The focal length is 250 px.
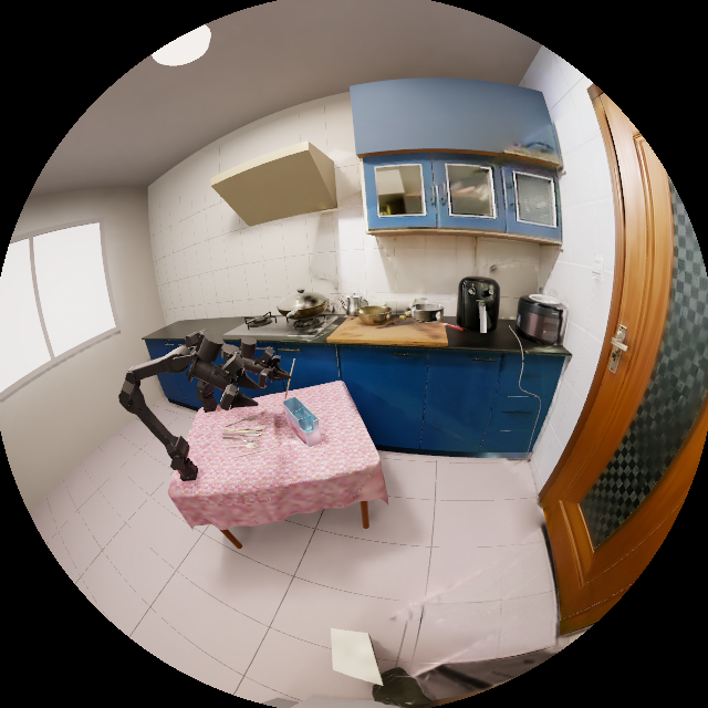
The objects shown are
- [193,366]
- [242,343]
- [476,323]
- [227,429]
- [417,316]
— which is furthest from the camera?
[417,316]

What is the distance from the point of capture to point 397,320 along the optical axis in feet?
4.933

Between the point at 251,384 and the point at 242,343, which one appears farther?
the point at 242,343

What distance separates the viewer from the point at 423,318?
53.88 inches

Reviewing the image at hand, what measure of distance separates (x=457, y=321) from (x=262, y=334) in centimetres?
117.1

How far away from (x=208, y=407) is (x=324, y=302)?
90.8 centimetres

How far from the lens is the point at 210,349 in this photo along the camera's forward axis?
569 mm

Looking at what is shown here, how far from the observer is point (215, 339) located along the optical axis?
1.928 ft

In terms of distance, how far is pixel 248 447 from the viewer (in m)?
0.867

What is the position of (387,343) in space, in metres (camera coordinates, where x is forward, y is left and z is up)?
(1.207, -0.164, 0.051)

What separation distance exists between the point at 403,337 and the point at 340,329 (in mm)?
385

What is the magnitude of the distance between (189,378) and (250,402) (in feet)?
0.625

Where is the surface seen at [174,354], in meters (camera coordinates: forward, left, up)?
(0.537, 0.471, -0.001)

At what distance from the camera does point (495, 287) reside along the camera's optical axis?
113.9 cm

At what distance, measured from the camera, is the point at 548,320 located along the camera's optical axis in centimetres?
98.9

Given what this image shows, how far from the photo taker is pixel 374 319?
4.543ft

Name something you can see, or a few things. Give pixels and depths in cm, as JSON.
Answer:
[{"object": "colander", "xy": [368, 319], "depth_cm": 139.3}, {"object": "wok", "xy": [302, 303], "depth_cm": 142.6}, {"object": "air fryer", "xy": [483, 309], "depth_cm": 112.5}, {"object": "rice cooker", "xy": [537, 316], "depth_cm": 102.9}, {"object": "chopping board", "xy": [433, 334], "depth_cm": 123.3}, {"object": "gas hob", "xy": [251, 326], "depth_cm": 165.6}]

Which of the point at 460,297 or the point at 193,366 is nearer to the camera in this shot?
the point at 193,366
